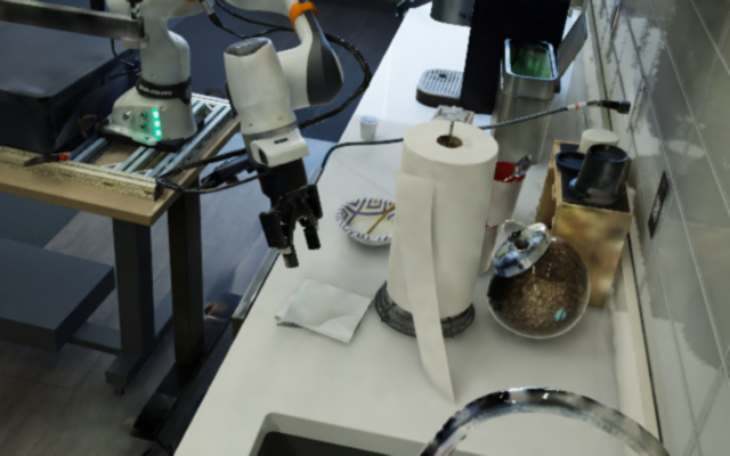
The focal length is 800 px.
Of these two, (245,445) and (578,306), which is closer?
(245,445)

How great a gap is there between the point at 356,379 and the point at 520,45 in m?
1.12

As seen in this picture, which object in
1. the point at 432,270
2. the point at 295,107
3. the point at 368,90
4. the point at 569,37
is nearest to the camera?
the point at 432,270

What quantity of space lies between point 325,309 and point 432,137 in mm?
346

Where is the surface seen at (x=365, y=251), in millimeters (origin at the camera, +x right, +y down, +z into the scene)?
(1, 44, 1510)

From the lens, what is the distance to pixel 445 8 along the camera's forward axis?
205.2cm

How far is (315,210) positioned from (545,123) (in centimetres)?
72.6

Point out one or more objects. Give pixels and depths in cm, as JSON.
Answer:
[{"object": "steel bin", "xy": [510, 92], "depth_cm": 178.8}, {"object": "black qr code sign", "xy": [664, 187], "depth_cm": 122.0}, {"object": "white paper towel roll", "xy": [448, 255], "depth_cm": 122.2}, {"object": "black wire towel holder", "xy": [386, 310], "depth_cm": 132.3}, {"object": "black canister", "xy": [606, 170], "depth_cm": 130.1}, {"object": "white paper napkin", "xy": [318, 311], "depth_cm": 132.6}]

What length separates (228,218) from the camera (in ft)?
10.46

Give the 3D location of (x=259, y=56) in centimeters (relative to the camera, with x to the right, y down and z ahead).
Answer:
(-15.4, -25.1, 116.6)

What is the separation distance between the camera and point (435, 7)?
2077 mm

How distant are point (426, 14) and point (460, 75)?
680 mm

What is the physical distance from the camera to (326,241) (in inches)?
60.20

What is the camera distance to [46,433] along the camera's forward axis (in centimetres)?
218.1

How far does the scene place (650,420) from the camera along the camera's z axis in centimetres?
105.7

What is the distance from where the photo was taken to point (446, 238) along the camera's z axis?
3.953 feet

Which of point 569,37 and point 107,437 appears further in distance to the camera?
point 107,437

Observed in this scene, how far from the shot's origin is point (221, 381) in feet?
3.89
